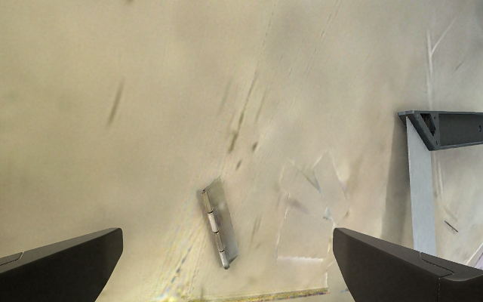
Question: How much do I need to move up or down, in my own frame, to center the gripper on the surface at (459, 136)?
Options: 3.3 cm down | 3.3 cm up
Answer: 3.3 cm up

Question: Q: how far are the fingertips from the surface at (419, 214)?
Options: 33.1 cm | 22.7 cm
Answer: 22.7 cm

Question: Left or right: which way must the jaws travel to line up with the surface at (459, 136)?
Options: left | right
Answer: right

Question: Along the approach direction, how far is the surface at (459, 136) past the fingertips?
Options: 33.1 cm | 19.2 cm
Answer: 19.2 cm

